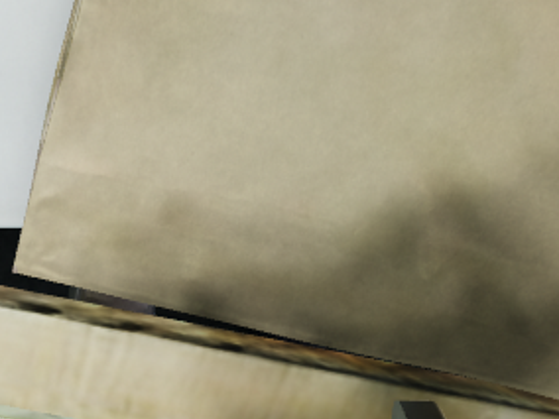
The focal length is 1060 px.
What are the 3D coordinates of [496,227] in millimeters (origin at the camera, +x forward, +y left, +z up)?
(428, -84, -8)

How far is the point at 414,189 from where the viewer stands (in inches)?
16.47

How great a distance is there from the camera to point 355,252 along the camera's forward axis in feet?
1.39

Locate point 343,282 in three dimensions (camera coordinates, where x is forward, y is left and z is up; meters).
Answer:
(0.429, -0.025, -0.029)

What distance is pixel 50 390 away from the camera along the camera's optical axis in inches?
24.70

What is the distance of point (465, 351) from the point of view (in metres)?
0.45

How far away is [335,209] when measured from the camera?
1.371 feet

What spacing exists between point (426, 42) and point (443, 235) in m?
0.08

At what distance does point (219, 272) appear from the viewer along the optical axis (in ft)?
1.38

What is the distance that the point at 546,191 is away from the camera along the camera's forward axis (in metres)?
0.42

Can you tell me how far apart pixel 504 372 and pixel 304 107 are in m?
0.15

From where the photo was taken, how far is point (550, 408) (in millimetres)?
689

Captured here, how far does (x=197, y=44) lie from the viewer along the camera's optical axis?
388 mm

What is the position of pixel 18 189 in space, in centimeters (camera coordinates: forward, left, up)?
(41.8, 10.5, 0.8)

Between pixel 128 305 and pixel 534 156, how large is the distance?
1.055 ft
